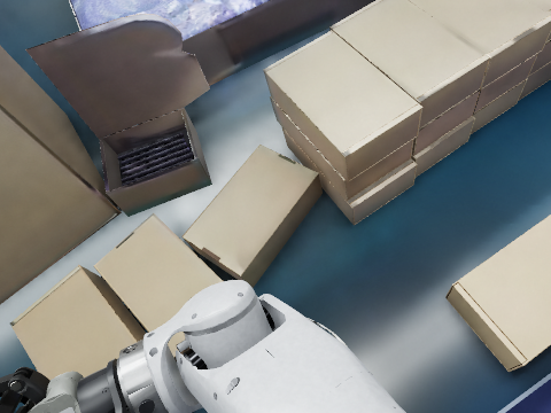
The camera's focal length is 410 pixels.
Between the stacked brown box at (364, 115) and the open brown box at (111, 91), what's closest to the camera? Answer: The stacked brown box.
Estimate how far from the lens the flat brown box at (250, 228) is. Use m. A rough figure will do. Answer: 0.57 m.
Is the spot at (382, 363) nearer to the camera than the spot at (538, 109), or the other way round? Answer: The spot at (382, 363).
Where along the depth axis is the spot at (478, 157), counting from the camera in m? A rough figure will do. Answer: 0.61 m.
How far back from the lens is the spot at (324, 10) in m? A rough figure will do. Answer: 0.79 m.
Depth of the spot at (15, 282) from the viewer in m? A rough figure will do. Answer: 0.65 m.
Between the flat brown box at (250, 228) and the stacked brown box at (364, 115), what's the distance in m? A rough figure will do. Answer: 0.22 m.
